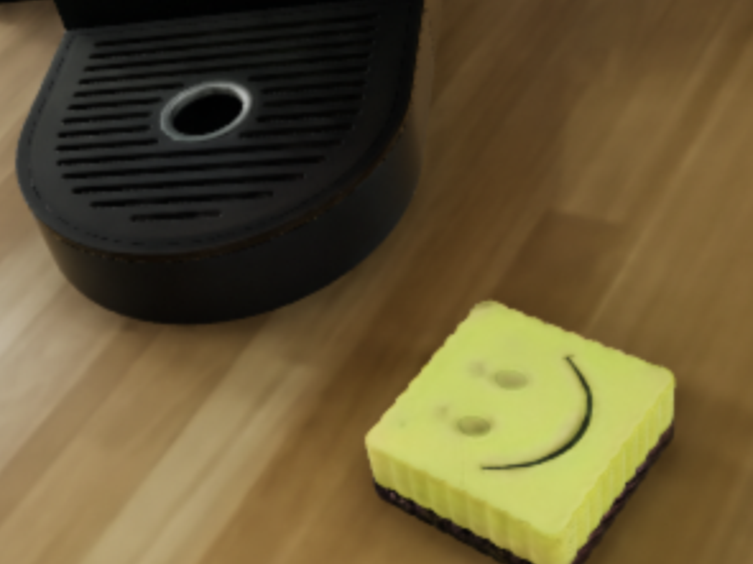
is the yellow whiteboard eraser thinner than 0.03 metres across
Reply YES or NO.
=> NO
What is the distance between the camera and the drip tray seen at (x=190, y=297)? Measure in meters. Digits only.
=> 0.322
Say how far the drip tray seen at (x=190, y=297) is from the yellow whiteboard eraser seen at (x=527, y=488). Measure in meters. Digits only.
=> 0.113
